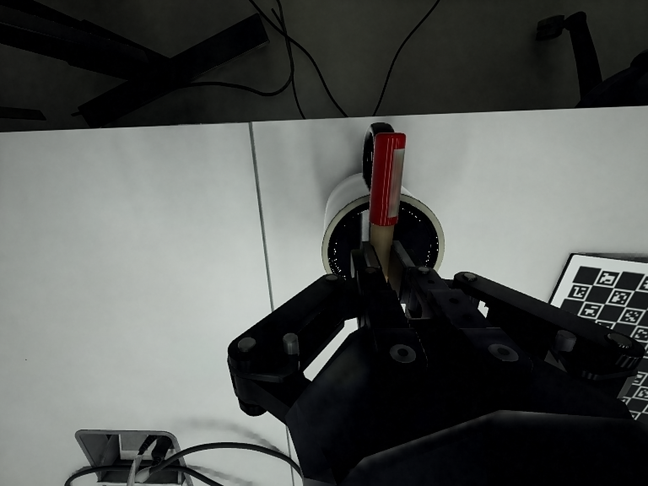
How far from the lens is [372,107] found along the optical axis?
89.4 centimetres

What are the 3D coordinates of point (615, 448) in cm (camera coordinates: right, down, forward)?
(3.6, 2.5, 3.4)

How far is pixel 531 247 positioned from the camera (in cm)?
28.0

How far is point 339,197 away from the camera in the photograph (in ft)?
0.686

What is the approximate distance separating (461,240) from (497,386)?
0.780ft

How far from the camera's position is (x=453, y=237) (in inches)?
10.99

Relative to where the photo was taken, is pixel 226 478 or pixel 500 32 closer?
pixel 226 478

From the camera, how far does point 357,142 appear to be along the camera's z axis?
0.249 metres

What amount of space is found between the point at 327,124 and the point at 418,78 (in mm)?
797

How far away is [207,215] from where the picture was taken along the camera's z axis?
0.281 metres

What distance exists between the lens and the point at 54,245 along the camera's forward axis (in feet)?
0.986

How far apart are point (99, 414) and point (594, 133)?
0.691m

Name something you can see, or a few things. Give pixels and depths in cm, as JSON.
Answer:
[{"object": "black cable", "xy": [224, 445], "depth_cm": 37.8}, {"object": "plug", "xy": [165, 443], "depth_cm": 46.3}]

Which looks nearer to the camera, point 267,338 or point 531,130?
point 267,338

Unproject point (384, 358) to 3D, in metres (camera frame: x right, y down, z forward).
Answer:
(0.015, 0.029, 0.069)

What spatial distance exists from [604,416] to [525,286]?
28.0 cm

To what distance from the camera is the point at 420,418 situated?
6.3 centimetres

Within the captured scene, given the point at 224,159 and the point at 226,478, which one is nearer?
the point at 224,159
